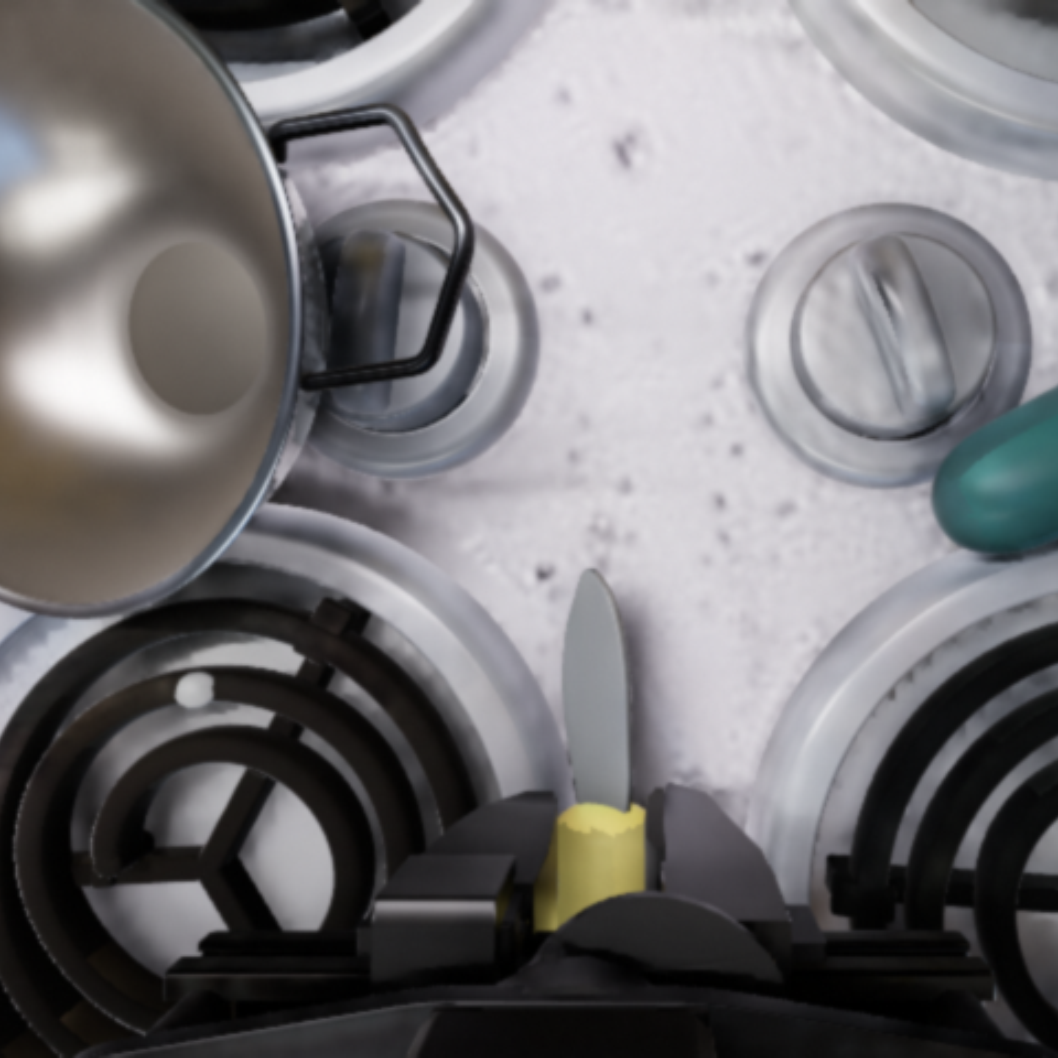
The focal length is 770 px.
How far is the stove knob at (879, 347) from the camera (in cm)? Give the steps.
Physical size ≈ 3.7 cm
Edge pixels: (820, 407), (967, 260)
Apparent size = √((967 − 820)² + (407 − 260)²) = 208 px
Distance = focal length × physical size / apparent size = 770 × 3.7 / 208 = 13.7 cm
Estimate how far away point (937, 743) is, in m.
0.132
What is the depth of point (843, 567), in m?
0.151
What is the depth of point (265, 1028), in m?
0.075
